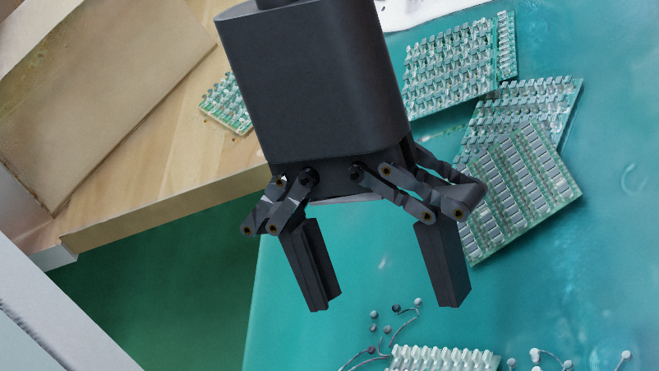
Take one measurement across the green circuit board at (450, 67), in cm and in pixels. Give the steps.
True span: about 8.1 cm
Edge pixels: (403, 85), (496, 50)
Span in the image = sqrt((496 - 403)^2 + (85 - 50)^2) = 99 px
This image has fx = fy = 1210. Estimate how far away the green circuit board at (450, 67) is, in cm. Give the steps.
Distance = focal length * true span / span in the image = 1210 * 8.1 / 99 = 99.0 cm
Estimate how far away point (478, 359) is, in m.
0.748
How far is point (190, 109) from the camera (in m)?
1.126
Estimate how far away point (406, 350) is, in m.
0.782
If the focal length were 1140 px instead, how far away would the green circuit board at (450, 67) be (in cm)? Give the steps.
Distance = focal length * true span / span in the image = 1140 * 8.1 / 99 = 93.3 cm
